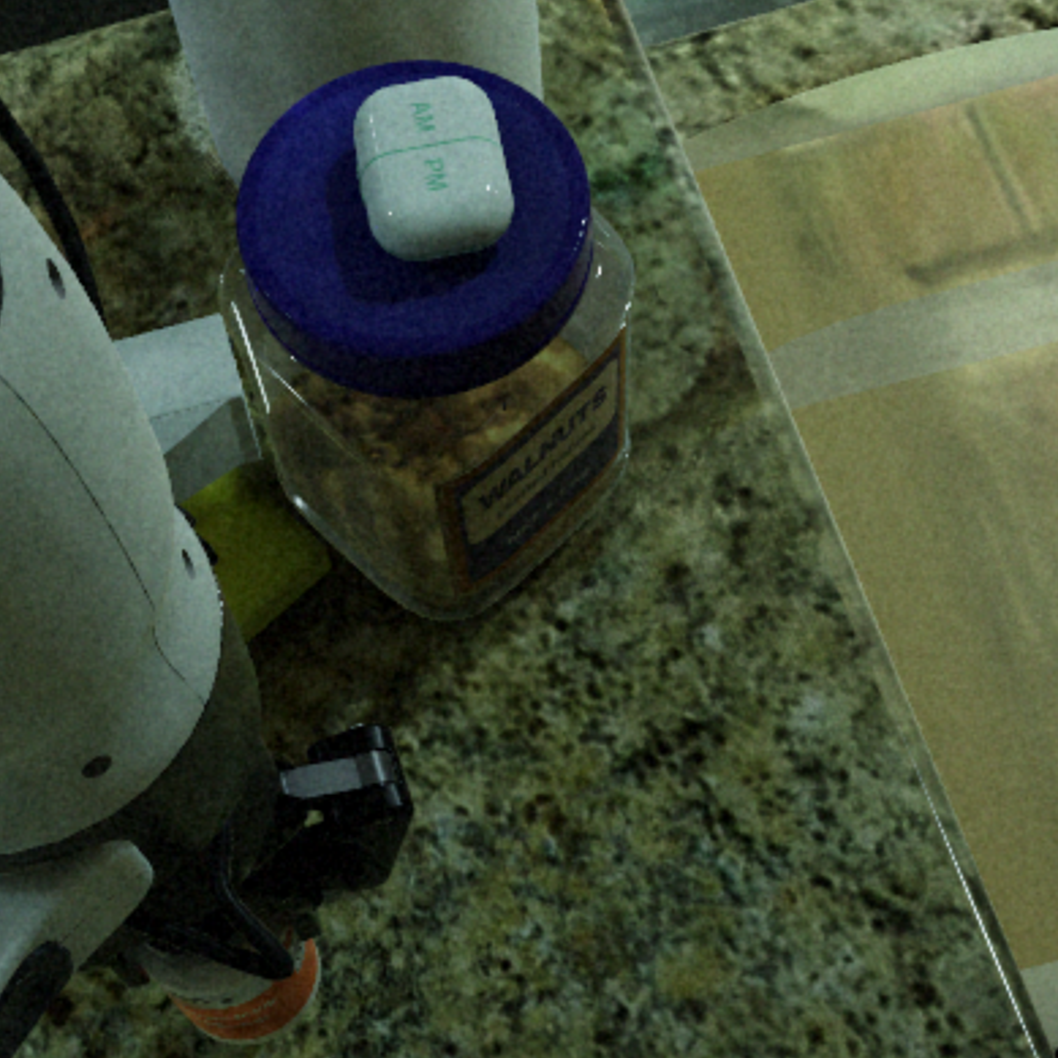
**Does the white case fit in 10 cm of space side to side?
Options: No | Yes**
Yes

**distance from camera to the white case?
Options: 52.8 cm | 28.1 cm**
52.8 cm

